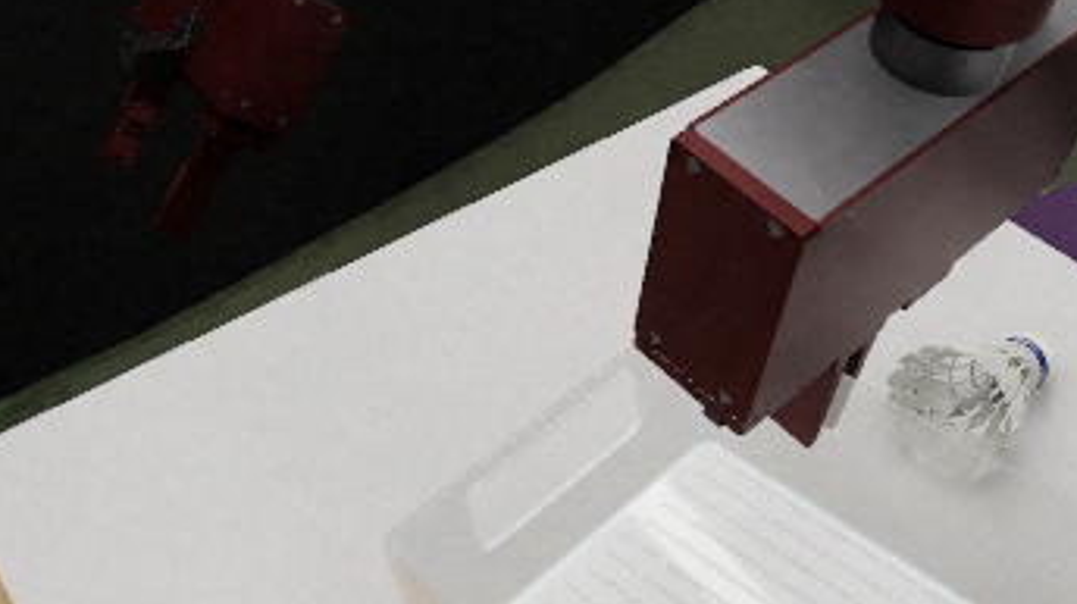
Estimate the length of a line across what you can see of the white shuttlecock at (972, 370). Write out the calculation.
Actual span ~ 4.9 cm
Edge pixels: (924, 344), (1026, 401)
Span in pixels = sqrt((1026 - 924)**2 + (401 - 344)**2) = 117 px
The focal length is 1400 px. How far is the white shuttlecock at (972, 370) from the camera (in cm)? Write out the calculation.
Depth = focal length * actual span / span in pixels = 1400 * 4.9 / 117 = 58.6 cm
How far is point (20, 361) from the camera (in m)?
1.635
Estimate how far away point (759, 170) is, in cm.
33.4
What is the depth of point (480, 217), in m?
0.765
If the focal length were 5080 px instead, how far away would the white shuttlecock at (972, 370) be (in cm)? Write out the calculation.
Depth = focal length * actual span / span in pixels = 5080 * 4.9 / 117 = 212.8 cm
